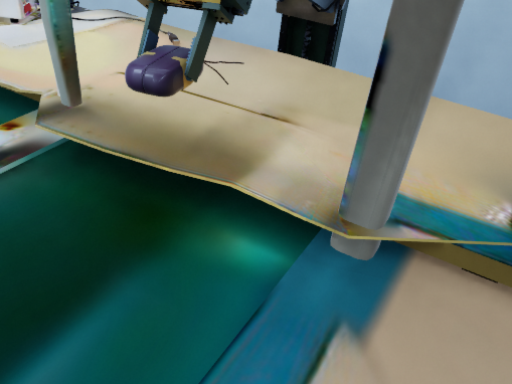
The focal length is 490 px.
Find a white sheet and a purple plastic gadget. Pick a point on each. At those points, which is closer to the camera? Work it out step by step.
White sheet: pixel (24, 29), depth ≈ 95.9 cm
Purple plastic gadget: pixel (165, 76), depth ≈ 56.7 cm
Compare the depths: 56.7 < 95.9
Answer: purple plastic gadget
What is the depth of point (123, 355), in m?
0.454
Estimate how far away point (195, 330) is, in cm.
48.4
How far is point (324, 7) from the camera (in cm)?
99.0
